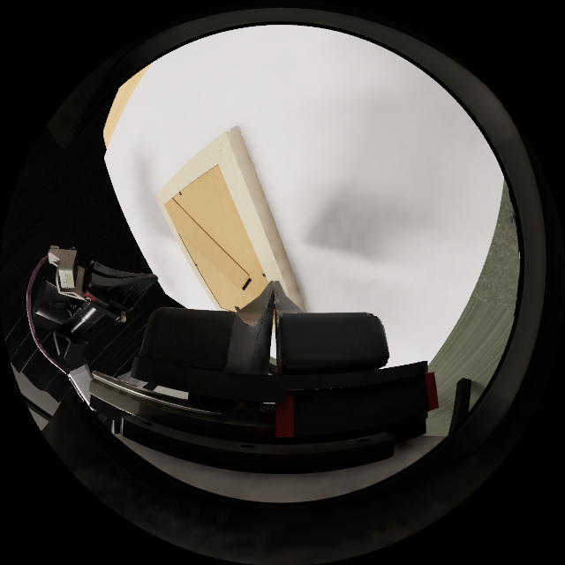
Prompt: Is point (331,226) set back farther from the camera than point (419,188)? Yes or no?
Response: yes

Prompt: Point (342,145) nearer to the lens than point (363,97)? Yes or no?
Response: no

Prompt: Estimate the distance from the camera to point (356,102). Reply in plain English.
Response: It's roughly 7.7 cm from the lens.

Prompt: is point (309,169) closer than 8 cm to the camera
Yes or no?
Response: no

Prompt: Camera distance of point (244,199)? Reply in plain English.
Response: Maybe 15.3 cm.

Prompt: Could you tell me how far apart point (342,145) and point (309,169) really are? Reply in plain English.
Response: Close to 3.2 cm.

